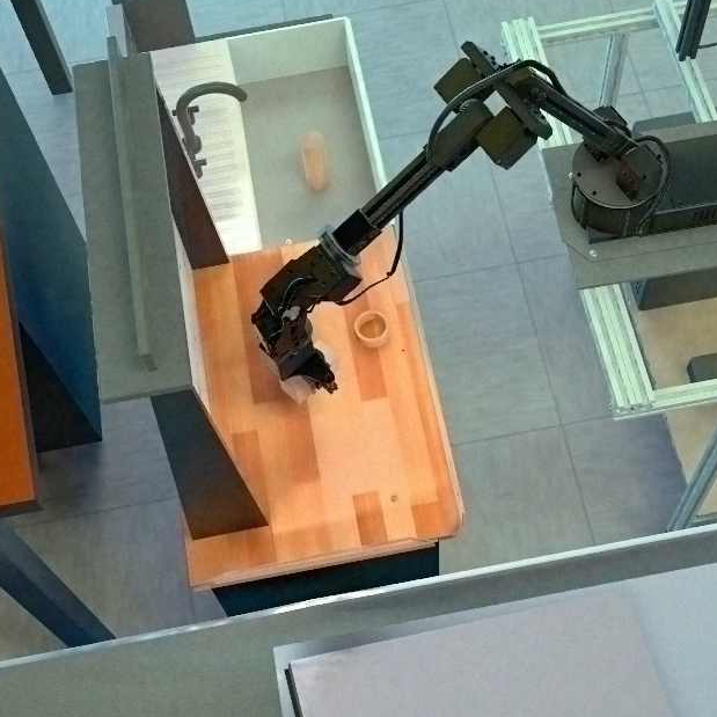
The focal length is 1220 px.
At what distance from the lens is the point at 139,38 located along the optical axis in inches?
62.62

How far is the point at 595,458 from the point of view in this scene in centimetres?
188.8

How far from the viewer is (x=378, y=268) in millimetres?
1439

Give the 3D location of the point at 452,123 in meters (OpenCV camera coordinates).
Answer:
(0.083, -0.208, 1.074)

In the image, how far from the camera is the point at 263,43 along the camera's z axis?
1632 mm

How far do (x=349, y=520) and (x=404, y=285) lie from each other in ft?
0.97

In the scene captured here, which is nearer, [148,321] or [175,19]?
[148,321]

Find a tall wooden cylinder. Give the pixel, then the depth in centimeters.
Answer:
(314, 138), 153.5 centimeters

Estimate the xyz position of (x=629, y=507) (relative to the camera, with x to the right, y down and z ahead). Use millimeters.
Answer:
(412, 227, 1848)

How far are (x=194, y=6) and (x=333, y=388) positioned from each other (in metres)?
1.36

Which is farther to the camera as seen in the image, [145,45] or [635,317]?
[635,317]

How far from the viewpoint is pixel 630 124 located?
7.123ft

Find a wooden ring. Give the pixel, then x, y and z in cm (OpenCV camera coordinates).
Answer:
(371,342), at (1.4, -1.8, 137.9)

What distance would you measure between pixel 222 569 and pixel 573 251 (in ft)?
1.70

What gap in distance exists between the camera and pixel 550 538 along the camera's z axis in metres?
1.83

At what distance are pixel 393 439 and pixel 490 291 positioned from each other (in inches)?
29.42

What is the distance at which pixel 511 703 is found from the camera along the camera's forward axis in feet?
3.37

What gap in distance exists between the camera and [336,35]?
1.64 meters

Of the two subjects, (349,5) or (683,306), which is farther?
(349,5)
